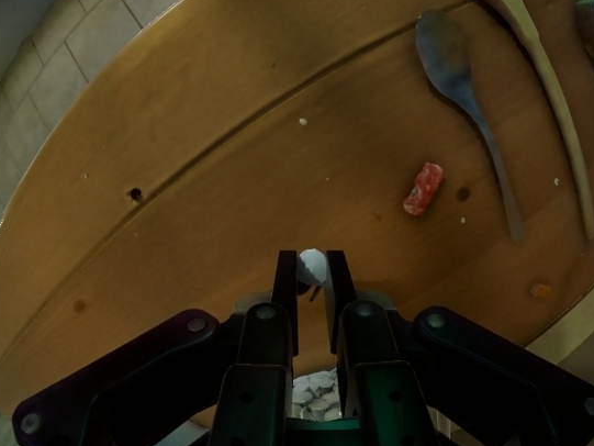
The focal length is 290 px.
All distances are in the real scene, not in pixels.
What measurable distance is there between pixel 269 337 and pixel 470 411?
0.056 metres

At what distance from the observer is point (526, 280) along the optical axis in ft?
0.626

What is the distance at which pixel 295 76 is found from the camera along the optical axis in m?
0.137

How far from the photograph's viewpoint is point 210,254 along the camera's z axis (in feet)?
0.573

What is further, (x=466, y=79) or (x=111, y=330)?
(x=111, y=330)

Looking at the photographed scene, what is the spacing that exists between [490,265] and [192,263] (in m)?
0.209

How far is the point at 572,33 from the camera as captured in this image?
4.50 inches

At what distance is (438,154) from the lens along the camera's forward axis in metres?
0.153

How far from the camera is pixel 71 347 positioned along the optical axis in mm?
214

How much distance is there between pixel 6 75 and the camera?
2.630ft

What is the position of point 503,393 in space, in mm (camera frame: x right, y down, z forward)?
(46, 38, 47)

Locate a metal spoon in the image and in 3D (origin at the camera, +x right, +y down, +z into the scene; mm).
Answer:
(455, 70), at (88, -85, 132)

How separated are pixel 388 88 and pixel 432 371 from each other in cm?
13.4

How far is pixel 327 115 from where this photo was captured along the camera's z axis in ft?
0.477

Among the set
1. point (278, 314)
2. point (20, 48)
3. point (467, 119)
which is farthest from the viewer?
point (20, 48)

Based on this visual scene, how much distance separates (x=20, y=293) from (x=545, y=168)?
463 millimetres

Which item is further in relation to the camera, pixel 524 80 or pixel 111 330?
pixel 111 330

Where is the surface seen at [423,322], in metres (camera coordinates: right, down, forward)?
(0.032, 0.025, 0.067)
